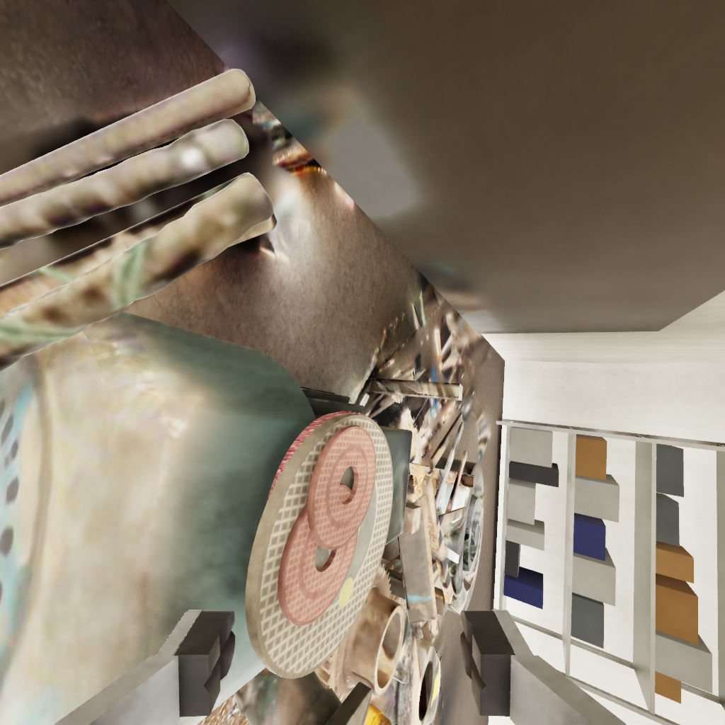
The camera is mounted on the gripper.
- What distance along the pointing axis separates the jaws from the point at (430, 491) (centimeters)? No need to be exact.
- About 33 cm.
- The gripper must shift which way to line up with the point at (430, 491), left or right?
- Right.
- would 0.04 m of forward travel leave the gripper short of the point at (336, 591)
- No.
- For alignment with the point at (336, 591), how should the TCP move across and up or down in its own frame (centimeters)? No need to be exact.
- Left by 1 cm / down by 1 cm.
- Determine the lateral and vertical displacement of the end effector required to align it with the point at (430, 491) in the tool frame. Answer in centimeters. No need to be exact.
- Right by 10 cm / down by 10 cm.
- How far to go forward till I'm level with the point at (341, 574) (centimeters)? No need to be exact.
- About 3 cm.
